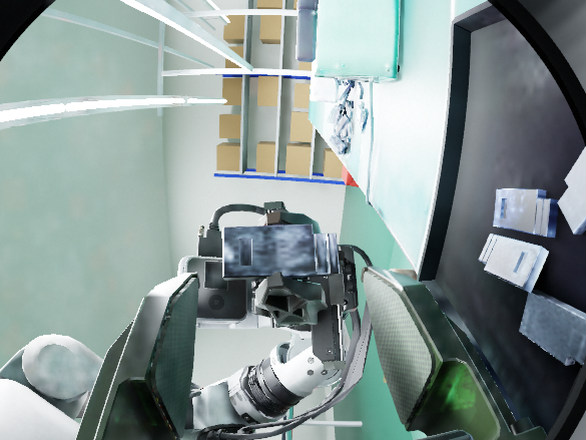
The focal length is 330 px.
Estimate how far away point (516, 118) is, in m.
0.125
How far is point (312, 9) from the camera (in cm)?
31.3
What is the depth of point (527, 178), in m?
0.119
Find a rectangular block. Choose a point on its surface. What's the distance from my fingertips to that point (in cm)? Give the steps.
Where the fingertips would meet: at (283, 279), depth ≈ 11.0 cm
Rectangular block: at (283, 253), depth ≈ 11.8 cm
Forward = object depth - fingertip depth = 11.8 - 11.0 = 0.8 cm
Right of the fingertips ≈ 0.1 cm
Down from the fingertips ≈ -0.8 cm
Straight-line distance = sqrt(forward^2 + right^2 + down^2) = sqrt(0.8^2 + 0.1^2 + (-0.8)^2) = 1.1 cm
